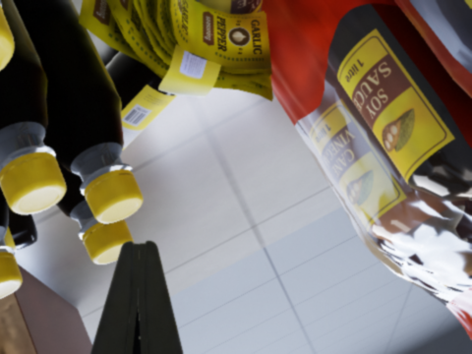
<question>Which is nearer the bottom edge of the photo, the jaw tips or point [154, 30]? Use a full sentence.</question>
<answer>The jaw tips are nearer the bottom of the photo than point [154, 30].</answer>
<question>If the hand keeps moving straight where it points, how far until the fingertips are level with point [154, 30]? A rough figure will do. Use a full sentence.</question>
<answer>The forward offset of point [154, 30] from the gripper's fingertips along the gripper's axis is 0.32 m.</answer>
